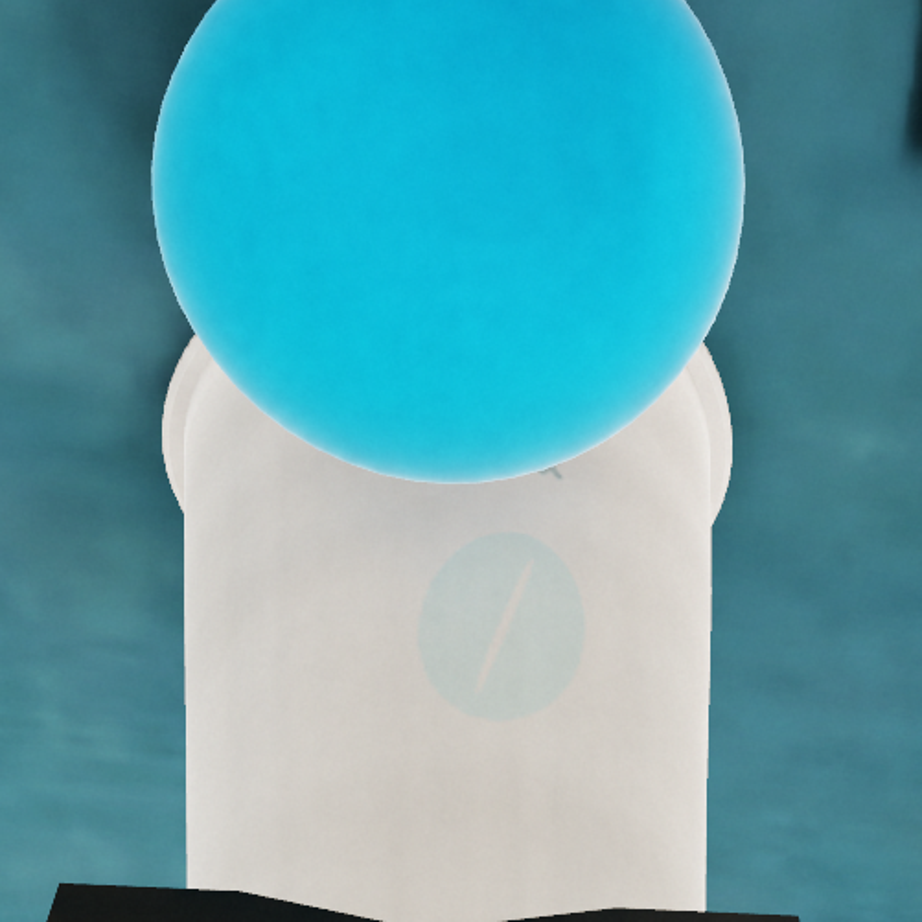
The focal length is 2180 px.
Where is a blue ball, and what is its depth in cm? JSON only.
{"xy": [444, 153], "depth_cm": 20.2}
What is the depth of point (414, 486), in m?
0.243
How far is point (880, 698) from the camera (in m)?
0.328
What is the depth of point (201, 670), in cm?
24.7
